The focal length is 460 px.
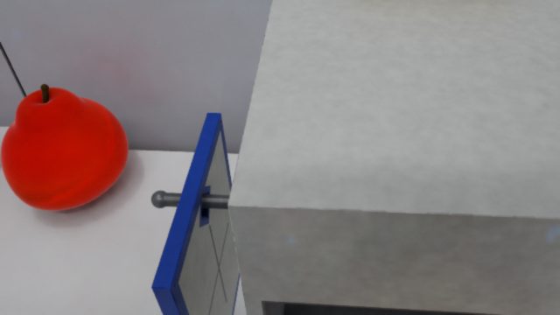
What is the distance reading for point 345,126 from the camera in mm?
146

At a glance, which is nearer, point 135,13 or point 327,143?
point 327,143

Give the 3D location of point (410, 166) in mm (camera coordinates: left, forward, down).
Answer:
(-37, 132, 3)

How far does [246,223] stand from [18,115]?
0.827 ft

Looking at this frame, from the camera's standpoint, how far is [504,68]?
16.6 cm

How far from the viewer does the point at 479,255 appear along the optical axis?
0.13 meters

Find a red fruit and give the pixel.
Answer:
(63, 149)

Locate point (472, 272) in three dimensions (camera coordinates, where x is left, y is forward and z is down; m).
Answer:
(-0.056, 0.136, 0.034)

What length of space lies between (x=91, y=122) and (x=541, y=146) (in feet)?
0.93

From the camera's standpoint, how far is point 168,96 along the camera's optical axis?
39.7 cm

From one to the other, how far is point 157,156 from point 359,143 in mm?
285

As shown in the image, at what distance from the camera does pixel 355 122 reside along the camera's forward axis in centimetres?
14.8

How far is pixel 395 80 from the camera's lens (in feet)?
0.54

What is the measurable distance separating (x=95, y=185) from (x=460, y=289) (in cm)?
26.5

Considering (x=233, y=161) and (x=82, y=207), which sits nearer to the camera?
(x=82, y=207)

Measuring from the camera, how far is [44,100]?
32.1 cm

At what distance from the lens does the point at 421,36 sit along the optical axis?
0.607 feet

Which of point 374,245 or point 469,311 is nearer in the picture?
point 374,245
